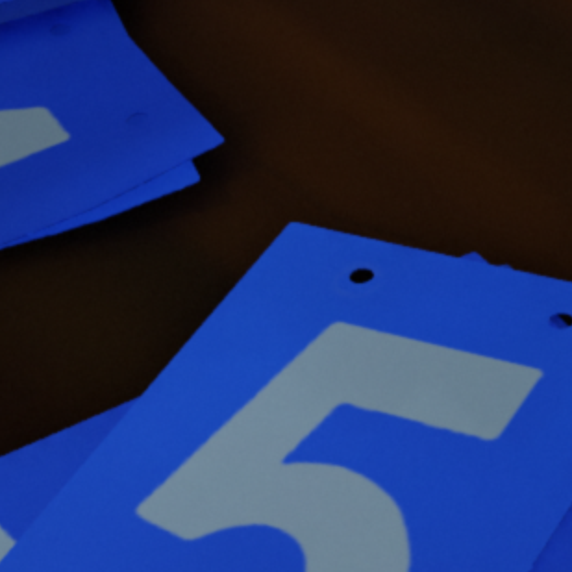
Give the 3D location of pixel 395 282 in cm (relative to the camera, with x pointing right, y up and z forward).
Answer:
(1.9, 0.1, 41.4)

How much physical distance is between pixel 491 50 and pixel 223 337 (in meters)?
0.105

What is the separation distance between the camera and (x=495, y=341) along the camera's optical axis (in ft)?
1.305

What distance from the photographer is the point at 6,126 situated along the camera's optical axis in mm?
464

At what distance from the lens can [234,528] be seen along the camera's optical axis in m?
0.369

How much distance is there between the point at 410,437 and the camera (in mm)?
381

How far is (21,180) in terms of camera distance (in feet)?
1.476

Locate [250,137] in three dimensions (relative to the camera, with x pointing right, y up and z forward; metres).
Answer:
(-0.007, 0.029, 0.461)

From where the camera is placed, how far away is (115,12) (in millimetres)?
490

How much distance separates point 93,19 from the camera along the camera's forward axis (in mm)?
488

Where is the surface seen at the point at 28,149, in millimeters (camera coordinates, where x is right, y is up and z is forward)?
(-50, 27, 457)

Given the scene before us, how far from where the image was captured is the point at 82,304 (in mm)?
427

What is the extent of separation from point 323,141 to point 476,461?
0.341 ft

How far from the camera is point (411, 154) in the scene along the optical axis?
453mm
